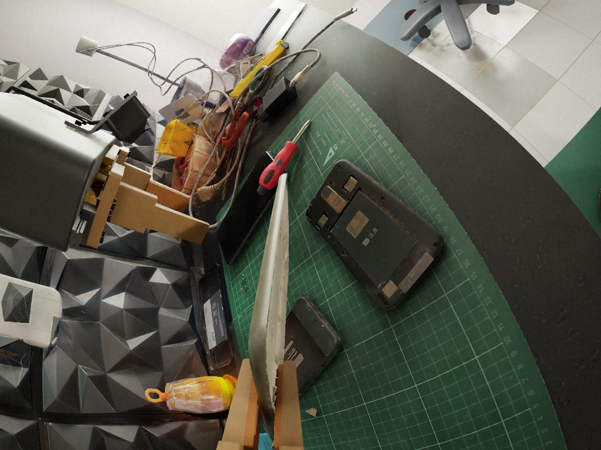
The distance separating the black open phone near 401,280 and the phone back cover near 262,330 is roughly 6.0 in.
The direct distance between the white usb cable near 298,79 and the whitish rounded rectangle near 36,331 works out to 19.0 in.
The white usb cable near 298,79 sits 14.3 in from the camera.
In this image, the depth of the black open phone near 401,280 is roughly 7.9 in.
